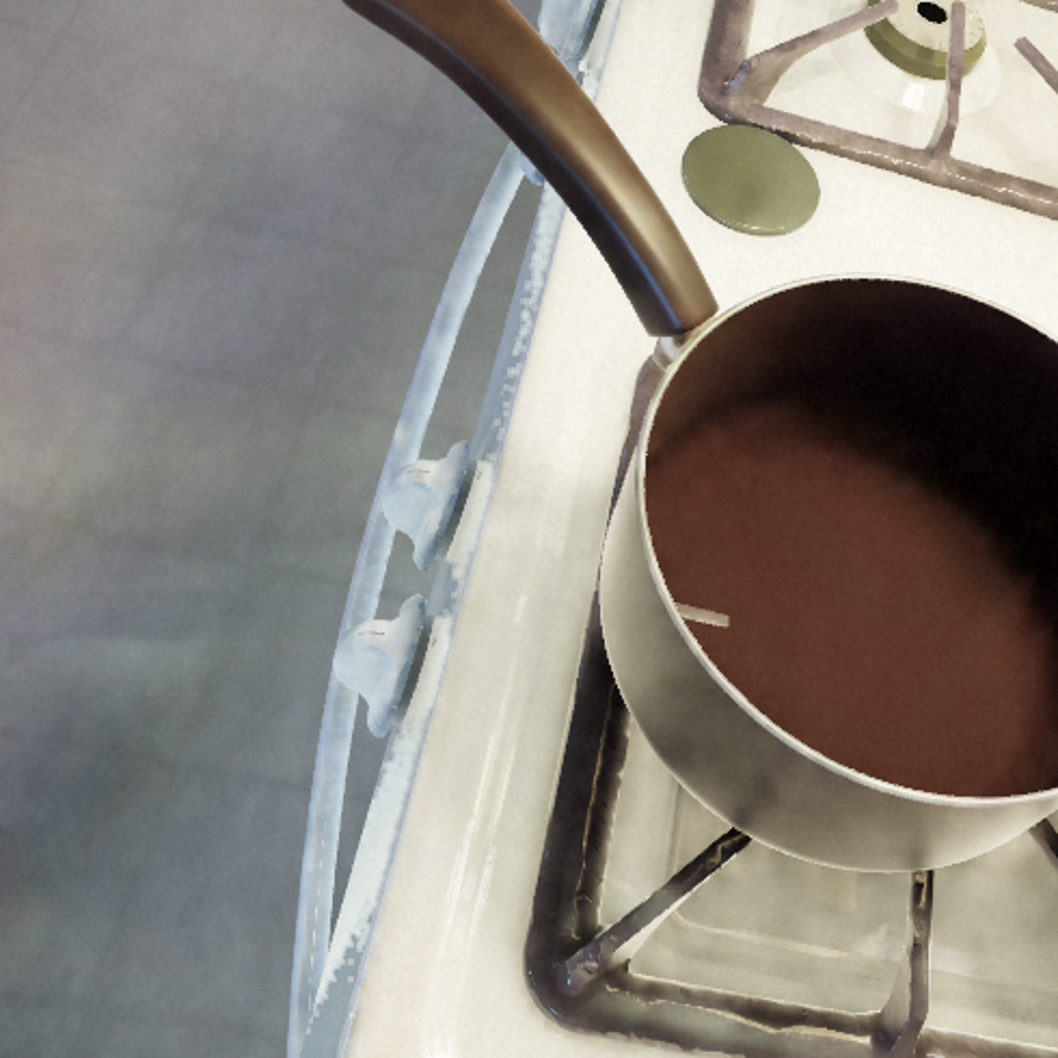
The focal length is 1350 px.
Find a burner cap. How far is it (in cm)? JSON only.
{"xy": [748, 160], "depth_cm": 62.2}
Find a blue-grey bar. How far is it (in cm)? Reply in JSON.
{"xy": [460, 299], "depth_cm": 74.2}
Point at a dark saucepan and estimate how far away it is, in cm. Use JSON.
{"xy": [985, 538], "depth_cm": 51.3}
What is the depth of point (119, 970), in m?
1.206
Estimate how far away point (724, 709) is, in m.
0.367
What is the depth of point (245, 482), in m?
1.485
